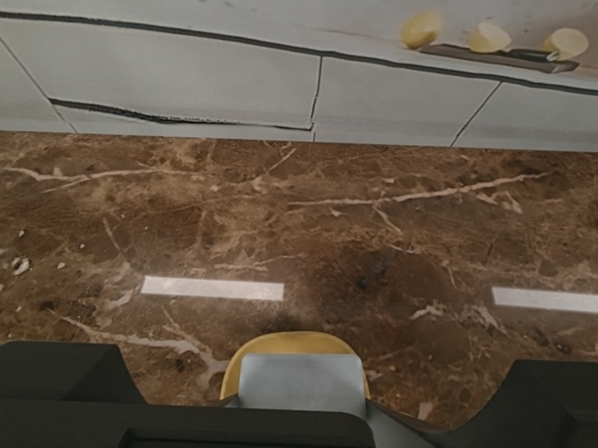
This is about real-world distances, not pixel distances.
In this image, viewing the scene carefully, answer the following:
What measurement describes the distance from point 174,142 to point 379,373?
0.316m

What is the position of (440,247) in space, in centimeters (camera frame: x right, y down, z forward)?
(13.4, 2.2, 28.0)

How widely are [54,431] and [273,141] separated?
335 mm

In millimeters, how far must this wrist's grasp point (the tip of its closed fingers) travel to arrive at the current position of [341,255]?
149

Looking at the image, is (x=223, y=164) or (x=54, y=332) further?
(x=223, y=164)

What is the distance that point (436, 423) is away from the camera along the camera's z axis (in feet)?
0.694

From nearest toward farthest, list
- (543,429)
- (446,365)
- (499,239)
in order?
(543,429)
(446,365)
(499,239)

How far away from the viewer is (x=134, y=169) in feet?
1.063

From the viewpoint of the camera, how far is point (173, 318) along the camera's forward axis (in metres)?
0.246

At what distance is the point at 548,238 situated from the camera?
28.5 centimetres

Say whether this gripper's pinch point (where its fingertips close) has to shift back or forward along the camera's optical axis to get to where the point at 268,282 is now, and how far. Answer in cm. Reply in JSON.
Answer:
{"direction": "forward", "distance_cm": 11.9}

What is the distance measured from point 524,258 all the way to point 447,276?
0.078 metres

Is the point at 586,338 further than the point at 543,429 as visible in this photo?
Yes

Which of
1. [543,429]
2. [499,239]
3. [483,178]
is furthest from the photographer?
[483,178]

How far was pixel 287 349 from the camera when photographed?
21.5cm

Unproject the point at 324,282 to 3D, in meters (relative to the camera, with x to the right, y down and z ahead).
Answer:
(0.023, 0.052, 0.262)

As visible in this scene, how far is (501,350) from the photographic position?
0.235 metres

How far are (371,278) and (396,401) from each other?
95 mm

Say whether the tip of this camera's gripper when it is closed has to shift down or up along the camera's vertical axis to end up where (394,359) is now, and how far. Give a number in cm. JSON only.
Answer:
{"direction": "down", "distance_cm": 2.0}

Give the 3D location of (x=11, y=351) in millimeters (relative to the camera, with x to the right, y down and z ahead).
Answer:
(-44, 20, 46)

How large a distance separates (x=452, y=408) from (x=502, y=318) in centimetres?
8.7

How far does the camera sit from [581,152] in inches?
13.39

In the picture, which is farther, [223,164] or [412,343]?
[223,164]

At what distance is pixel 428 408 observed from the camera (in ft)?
0.708

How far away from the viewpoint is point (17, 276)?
0.263 m

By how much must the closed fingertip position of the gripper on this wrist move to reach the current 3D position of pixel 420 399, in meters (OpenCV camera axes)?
(0.090, 0.043, 0.076)

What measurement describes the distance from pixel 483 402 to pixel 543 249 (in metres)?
0.156
